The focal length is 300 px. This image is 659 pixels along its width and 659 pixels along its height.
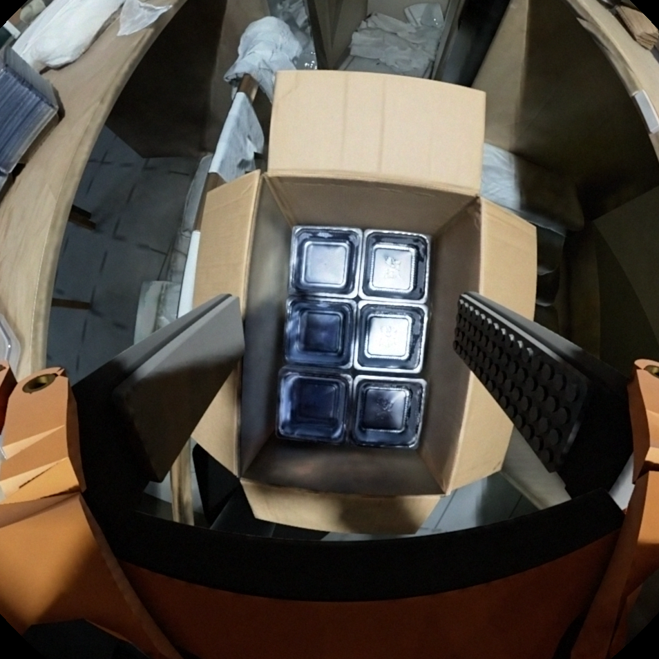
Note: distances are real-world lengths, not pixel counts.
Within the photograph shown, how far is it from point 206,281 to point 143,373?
0.32 metres

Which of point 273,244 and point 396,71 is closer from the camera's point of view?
point 273,244

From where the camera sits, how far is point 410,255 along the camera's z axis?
448 mm

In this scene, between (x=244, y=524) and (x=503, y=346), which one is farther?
(x=244, y=524)

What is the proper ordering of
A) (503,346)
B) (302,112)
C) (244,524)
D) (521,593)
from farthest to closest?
1. (244,524)
2. (302,112)
3. (503,346)
4. (521,593)

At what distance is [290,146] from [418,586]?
0.34 meters

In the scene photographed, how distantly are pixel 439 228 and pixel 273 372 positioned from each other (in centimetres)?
31.8

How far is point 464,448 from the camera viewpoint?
29.4cm

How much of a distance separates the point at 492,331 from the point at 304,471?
32.9 cm

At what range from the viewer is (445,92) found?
9.06 inches

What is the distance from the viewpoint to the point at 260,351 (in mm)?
362

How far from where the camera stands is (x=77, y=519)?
0.01 meters

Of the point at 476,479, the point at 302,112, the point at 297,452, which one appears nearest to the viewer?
the point at 302,112

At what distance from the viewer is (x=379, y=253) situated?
17.79 inches

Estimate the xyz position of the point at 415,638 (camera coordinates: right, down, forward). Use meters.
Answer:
(0.005, 0.018, 0.011)

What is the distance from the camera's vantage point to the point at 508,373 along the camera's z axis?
0.06m

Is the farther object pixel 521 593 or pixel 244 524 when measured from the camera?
pixel 244 524

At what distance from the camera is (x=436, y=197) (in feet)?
0.97

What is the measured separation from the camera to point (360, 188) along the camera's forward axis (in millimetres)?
303

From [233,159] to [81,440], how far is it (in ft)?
2.13

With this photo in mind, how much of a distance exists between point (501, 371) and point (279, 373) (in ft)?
1.23

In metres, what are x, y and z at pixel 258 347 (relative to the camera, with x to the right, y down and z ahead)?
(-0.084, 0.022, 0.351)

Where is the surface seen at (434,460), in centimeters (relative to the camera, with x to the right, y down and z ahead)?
(13.2, 16.5, 34.2)
